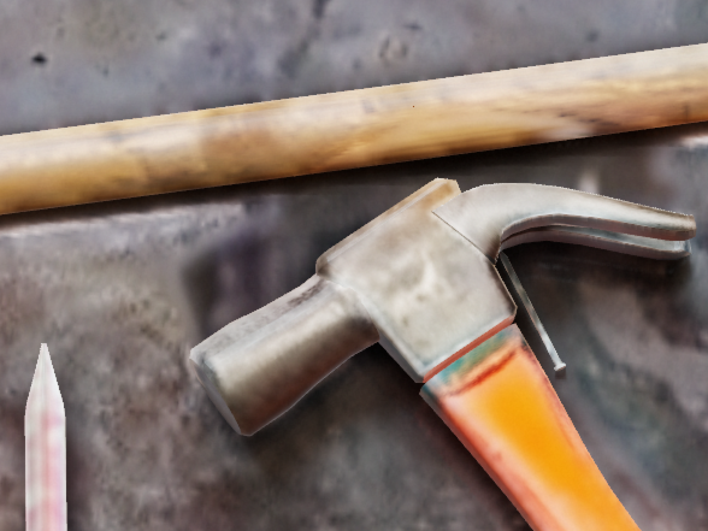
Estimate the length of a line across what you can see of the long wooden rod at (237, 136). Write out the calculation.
Physical span: about 1.8 cm
Opposite edges: (234, 106), (244, 182)
Span in the image = sqrt((244 - 234)^2 + (182 - 106)^2) = 77 px
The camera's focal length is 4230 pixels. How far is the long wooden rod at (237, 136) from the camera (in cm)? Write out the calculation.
Depth = focal length * physical span / span in the image = 4230 * 1.8 / 77 = 98.9 cm
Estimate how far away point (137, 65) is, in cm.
97.7
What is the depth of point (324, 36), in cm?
98.1
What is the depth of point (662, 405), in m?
0.955
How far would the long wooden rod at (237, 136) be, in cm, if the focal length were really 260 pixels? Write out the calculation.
Depth = focal length * physical span / span in the image = 260 * 1.8 / 77 = 6.1 cm
